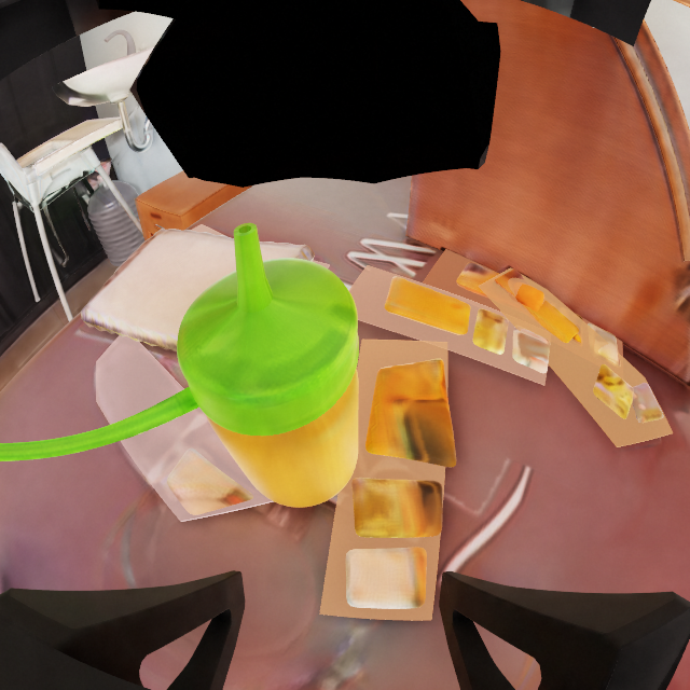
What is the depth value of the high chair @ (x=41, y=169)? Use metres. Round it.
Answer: 0.79 metres
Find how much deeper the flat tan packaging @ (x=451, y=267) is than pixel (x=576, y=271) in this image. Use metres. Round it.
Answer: 0.06 metres
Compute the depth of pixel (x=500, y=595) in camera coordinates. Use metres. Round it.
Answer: 0.06 metres
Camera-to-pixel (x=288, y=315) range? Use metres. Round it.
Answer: 0.10 metres
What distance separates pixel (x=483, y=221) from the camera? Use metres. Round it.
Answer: 0.27 metres
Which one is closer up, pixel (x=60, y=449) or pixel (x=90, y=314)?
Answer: pixel (x=60, y=449)
